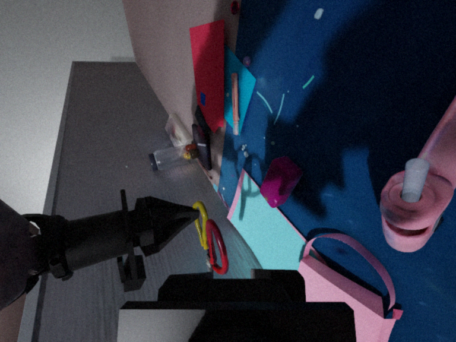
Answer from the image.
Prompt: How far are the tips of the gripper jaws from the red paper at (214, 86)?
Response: about 40.8 centimetres

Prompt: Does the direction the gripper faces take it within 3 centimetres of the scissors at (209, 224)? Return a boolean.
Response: false

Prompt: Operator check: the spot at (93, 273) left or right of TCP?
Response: left

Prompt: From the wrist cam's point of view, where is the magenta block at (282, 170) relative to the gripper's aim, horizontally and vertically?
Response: right by 7.9 centimetres, up by 11.9 centimetres

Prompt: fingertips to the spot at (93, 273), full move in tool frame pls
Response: left by 32.1 centimetres, down by 10.2 centimetres, forward by 25.0 centimetres

